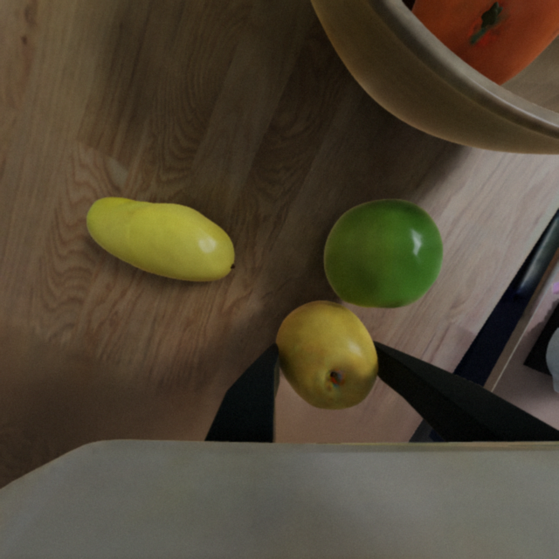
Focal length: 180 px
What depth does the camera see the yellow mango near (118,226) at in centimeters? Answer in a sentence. The photo places the yellow mango near (118,226) at a depth of 12.9 cm.
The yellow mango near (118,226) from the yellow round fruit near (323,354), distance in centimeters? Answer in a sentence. The vector from the yellow mango near (118,226) to the yellow round fruit near (323,354) has a length of 16.6 cm.
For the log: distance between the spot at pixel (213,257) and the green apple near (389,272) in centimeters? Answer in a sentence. The direct distance between the spot at pixel (213,257) and the green apple near (389,272) works out to 12.2 cm.
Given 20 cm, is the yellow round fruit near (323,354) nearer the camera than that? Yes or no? yes
